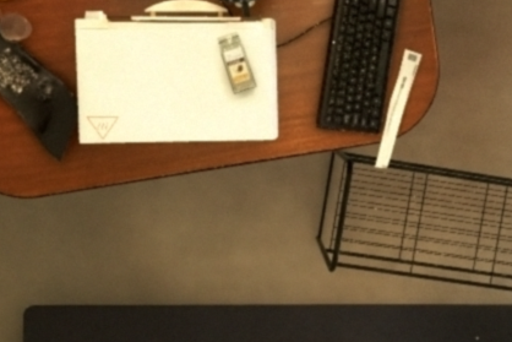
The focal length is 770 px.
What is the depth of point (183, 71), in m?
1.382
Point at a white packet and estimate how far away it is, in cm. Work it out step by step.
Location: (391, 126)
Endpoints: (378, 166), (413, 51)
Apparent size = sqrt((413 - 378)**2 + (166 - 51)**2) = 120 px
True size ~ 25.6 cm
Depth = focal length * true size / apparent size = 770 * 25.6 / 120 = 164.3 cm
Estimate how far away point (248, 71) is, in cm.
135.3
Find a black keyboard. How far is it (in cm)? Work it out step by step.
Location: (349, 42)
Endpoints: (333, 17), (396, 27)
Apparent size = sqrt((396 - 333)**2 + (27 - 17)**2) = 64 px
True size ~ 13.7 cm
Depth = focal length * true size / apparent size = 770 * 13.7 / 64 = 164.8 cm
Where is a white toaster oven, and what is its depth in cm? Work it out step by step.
Location: (143, 59)
Endpoints: (77, 73), (276, 68)
Apparent size = sqrt((276 - 77)**2 + (73 - 68)**2) = 199 px
True size ~ 35.4 cm
Depth = focal length * true size / apparent size = 770 * 35.4 / 199 = 137.0 cm
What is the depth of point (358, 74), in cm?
160.4
